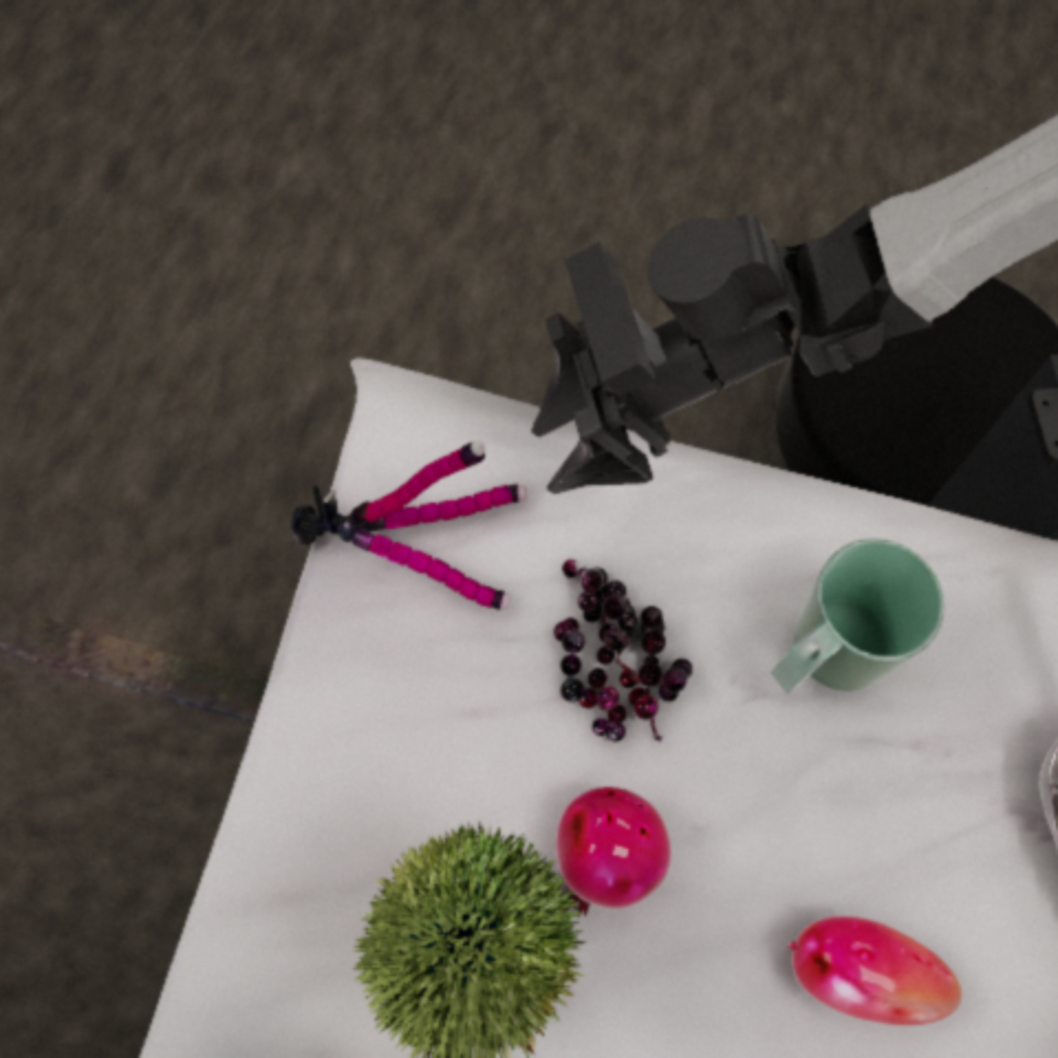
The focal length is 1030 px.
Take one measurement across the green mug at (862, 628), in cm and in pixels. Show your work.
Actual size: about 8.3 cm
Opposite edges: (806, 600), (915, 654)
Size in pixels = sqrt((915 - 806)^2 + (654 - 600)^2) = 122 px
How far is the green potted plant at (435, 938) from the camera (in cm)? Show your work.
Actual size: about 11.0 cm
Opposite edges: (354, 938), (577, 938)
Size in pixels = 577 - 354 = 223 px
Depth = focal length * actual size / size in pixels = 1030 * 11.0 / 223 = 50.8 cm
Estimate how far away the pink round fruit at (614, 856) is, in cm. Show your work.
Actual size: about 7.7 cm
Opposite edges: (600, 787), (625, 907)
Size in pixels = sqrt((625 - 600)^2 + (907 - 787)^2) = 123 px
Depth = focal length * actual size / size in pixels = 1030 * 7.7 / 123 = 64.5 cm
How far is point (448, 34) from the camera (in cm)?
198.7
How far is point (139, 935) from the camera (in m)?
1.334
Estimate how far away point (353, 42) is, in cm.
196.1
